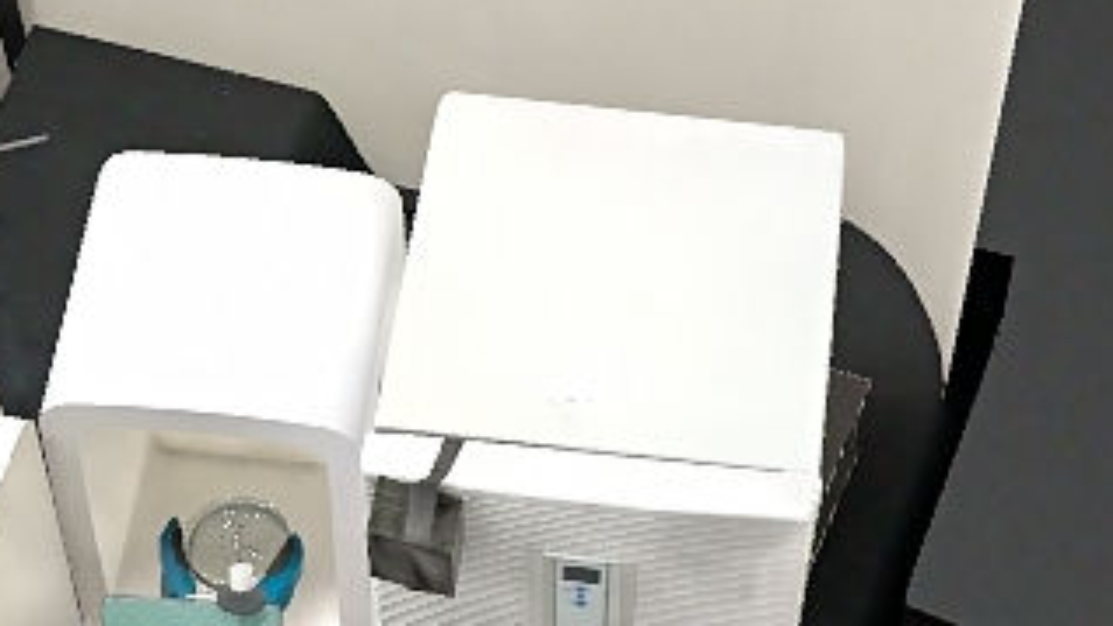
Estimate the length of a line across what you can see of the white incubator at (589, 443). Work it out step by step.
Actual size ≈ 33.4 cm
Edges: (375, 421), (818, 468)
Size in pixels = sqrt((818 - 375)^2 + (468 - 421)^2) = 445 px
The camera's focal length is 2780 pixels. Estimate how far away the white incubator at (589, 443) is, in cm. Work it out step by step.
Distance from the camera = focal length * actual size / size in pixels = 2780 * 33.4 / 445 = 208.7 cm
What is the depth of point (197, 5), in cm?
303.8
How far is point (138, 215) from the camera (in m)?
2.315
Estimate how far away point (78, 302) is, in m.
2.272
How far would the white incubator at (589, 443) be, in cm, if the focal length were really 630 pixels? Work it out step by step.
Distance from the camera = focal length * actual size / size in pixels = 630 * 33.4 / 445 = 47.3 cm
